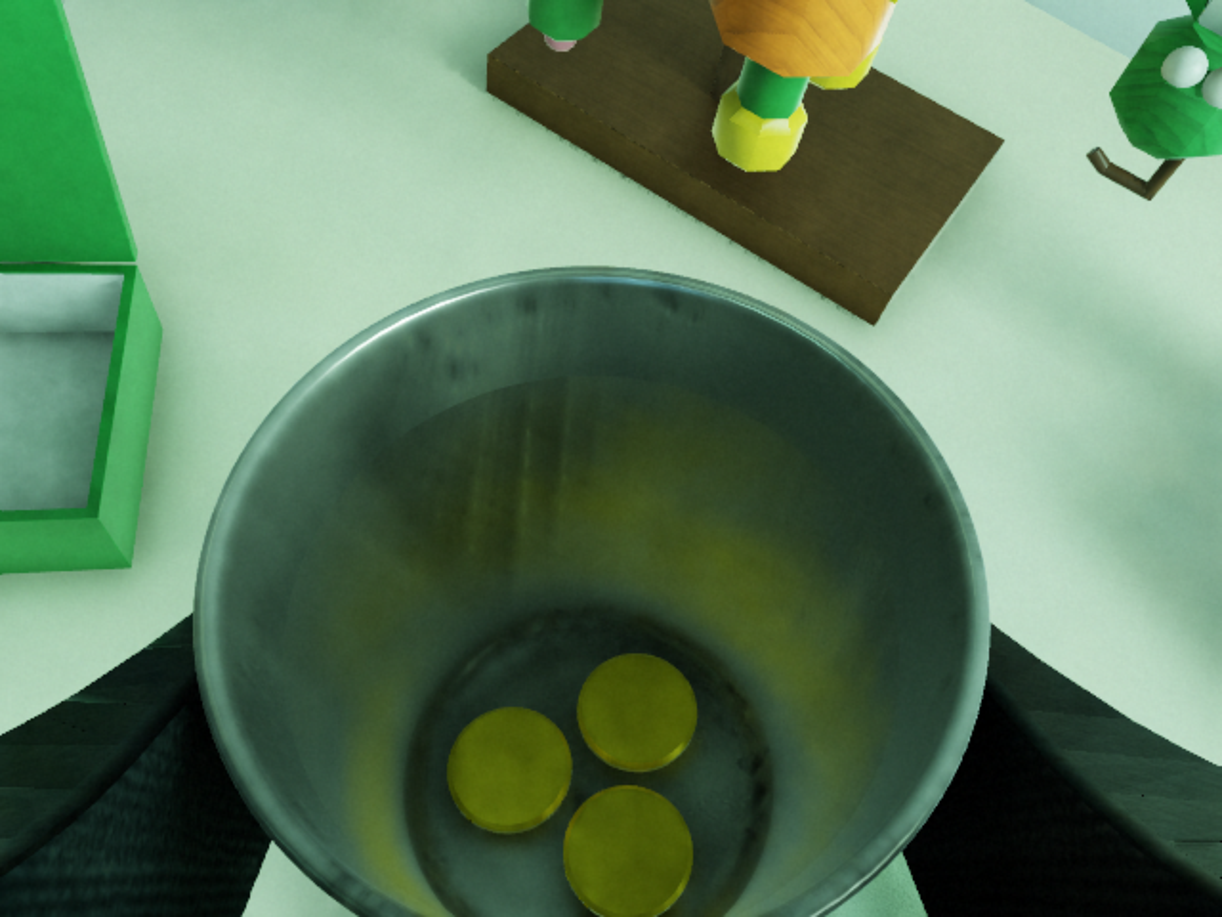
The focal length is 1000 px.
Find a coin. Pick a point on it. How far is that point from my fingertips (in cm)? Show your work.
Where the fingertips would meet: pixel (591, 636), depth ≈ 12.8 cm
Coin: pixel (613, 843), depth ≈ 15.4 cm
Forward = object depth - fingertip depth = 15.4 - 12.8 = 2.6 cm
Right of the fingertips ≈ 0.3 cm
Down from the fingertips ≈ 3.6 cm
Distance = sqrt(forward^2 + right^2 + down^2) = sqrt(2.6^2 + 0.3^2 + 3.6^2) = 4.5 cm
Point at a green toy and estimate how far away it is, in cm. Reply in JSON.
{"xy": [1184, 115], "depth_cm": 27.1}
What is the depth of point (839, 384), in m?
0.115
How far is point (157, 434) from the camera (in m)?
0.290
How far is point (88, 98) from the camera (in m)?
0.245
